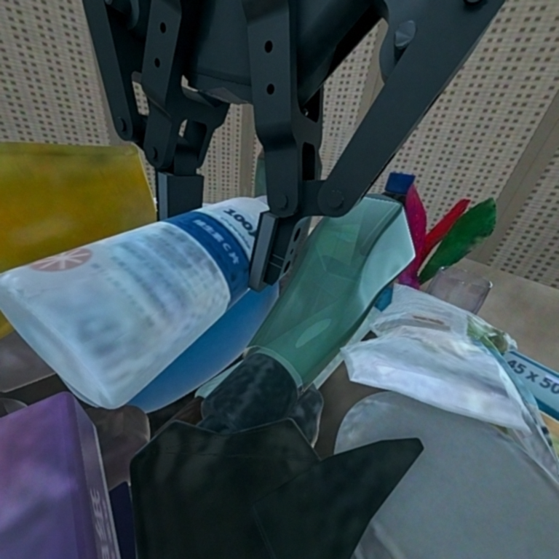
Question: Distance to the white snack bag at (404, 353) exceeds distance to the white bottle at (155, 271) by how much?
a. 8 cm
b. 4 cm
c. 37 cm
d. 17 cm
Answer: b. 4 cm

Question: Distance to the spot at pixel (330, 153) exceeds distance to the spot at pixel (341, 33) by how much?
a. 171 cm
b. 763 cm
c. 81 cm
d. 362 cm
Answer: c. 81 cm

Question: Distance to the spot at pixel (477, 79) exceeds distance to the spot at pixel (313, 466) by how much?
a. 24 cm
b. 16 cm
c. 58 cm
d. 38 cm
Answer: c. 58 cm

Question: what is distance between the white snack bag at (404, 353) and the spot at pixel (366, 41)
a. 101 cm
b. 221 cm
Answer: a. 101 cm

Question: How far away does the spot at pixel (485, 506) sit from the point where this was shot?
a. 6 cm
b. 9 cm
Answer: a. 6 cm

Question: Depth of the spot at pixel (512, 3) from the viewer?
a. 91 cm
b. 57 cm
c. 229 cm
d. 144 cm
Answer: b. 57 cm

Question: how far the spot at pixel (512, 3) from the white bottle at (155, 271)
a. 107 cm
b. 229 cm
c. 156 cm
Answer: a. 107 cm

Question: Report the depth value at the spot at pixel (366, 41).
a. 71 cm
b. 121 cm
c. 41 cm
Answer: a. 71 cm

